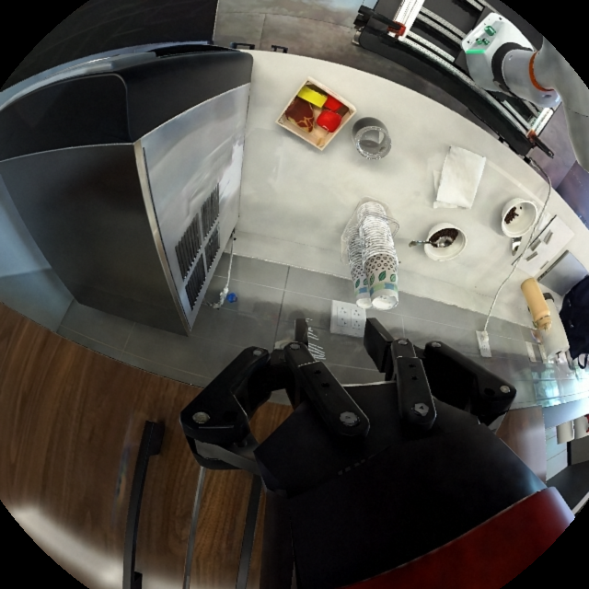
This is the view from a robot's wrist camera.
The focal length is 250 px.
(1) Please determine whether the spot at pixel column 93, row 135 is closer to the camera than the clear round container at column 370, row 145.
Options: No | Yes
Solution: Yes
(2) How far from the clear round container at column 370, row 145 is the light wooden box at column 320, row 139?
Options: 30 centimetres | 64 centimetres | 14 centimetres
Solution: 14 centimetres
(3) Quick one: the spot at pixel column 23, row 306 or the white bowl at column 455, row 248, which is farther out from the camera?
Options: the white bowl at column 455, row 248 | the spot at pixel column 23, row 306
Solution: the white bowl at column 455, row 248
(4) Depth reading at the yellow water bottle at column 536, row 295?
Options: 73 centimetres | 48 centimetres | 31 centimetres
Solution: 73 centimetres
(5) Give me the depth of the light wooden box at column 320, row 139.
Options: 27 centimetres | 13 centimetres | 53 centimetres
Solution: 53 centimetres
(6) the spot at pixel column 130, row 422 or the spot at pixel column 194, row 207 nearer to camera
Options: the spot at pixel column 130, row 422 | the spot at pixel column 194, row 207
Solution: the spot at pixel column 130, row 422
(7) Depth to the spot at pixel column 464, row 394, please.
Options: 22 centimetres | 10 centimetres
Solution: 10 centimetres
